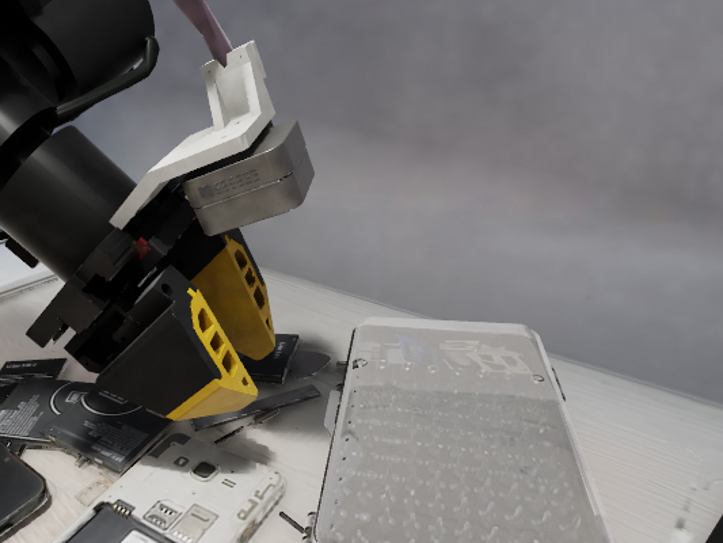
Give me the depth of pixel <175, 481>. Round it.

25 centimeters.

What's the difference between how far pixel <246, 459> is and how far the screwdriver bit case at pixel <448, 515> is from the camera? Round it.

8 centimeters.

How far is it from pixel <246, 459> over to the screwdriver bit case at pixel <448, 515>? Round it.

12 centimeters.

What is the direct line distance between pixel <147, 14> and pixel <175, 482>? Round it.

23 centimeters.

What's the depth to pixel <175, 482>? Round it.

25 centimeters.

